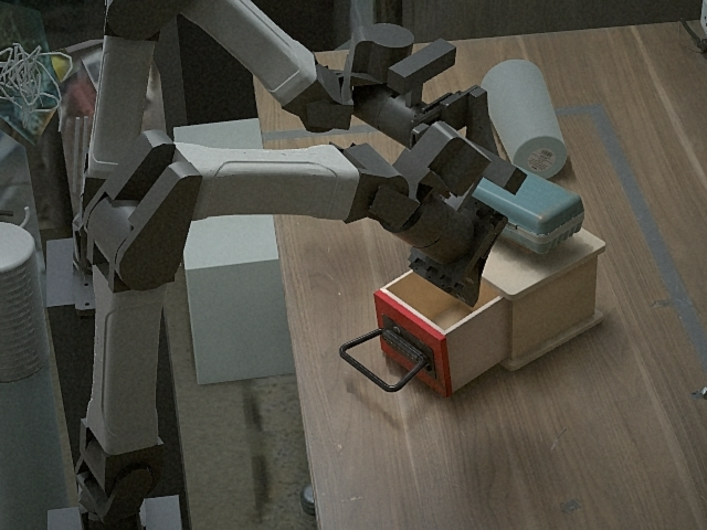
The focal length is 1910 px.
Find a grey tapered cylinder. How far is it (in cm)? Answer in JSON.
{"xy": [510, 102], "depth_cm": 252.4}
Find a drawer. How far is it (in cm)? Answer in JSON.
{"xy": [442, 349], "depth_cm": 211.2}
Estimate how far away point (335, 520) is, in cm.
201.1
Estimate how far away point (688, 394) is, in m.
2.152
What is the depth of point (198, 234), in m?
3.471
